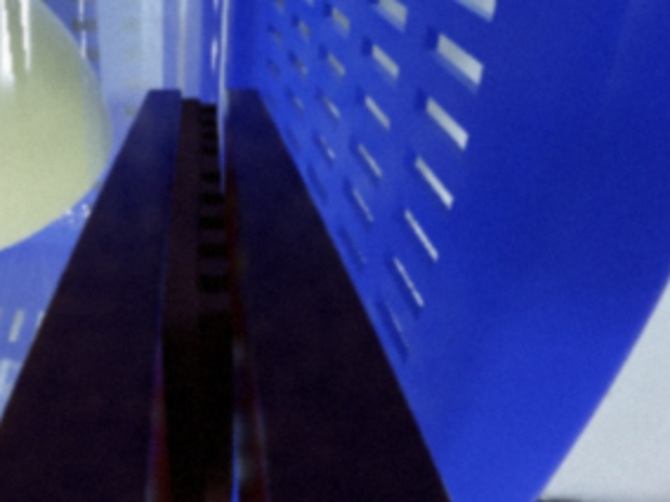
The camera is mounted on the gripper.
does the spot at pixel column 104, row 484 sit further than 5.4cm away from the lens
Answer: Nope.
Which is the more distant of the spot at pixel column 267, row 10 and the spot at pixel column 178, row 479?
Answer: The spot at pixel column 267, row 10.
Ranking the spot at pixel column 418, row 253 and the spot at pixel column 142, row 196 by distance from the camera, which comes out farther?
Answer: The spot at pixel column 418, row 253.
